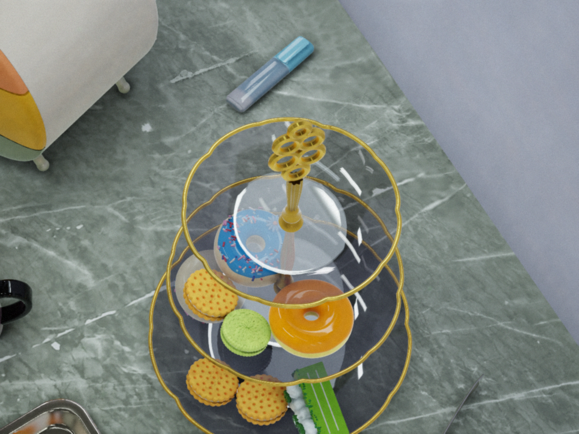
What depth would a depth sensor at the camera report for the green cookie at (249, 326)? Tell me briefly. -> Around 847 mm.
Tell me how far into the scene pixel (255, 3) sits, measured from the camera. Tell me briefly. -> About 1196 mm from the camera.
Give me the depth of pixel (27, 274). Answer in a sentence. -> It's about 1006 mm away.
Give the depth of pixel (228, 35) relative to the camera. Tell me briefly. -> Looks like 1170 mm.
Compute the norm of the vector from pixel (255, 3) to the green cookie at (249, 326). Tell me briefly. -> Looks like 485 mm.
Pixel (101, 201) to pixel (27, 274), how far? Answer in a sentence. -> My estimate is 106 mm.
